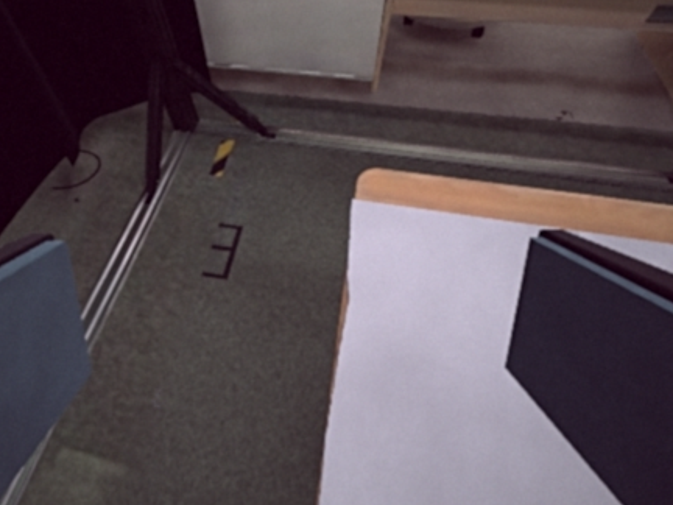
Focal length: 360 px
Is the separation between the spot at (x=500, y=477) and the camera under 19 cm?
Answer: no
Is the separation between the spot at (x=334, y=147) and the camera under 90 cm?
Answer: no
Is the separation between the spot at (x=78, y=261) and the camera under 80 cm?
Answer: no
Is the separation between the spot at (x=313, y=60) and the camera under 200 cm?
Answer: yes
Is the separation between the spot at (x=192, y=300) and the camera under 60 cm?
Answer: no
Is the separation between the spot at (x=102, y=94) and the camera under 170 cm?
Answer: yes
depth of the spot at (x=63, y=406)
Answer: approx. 6.0 cm
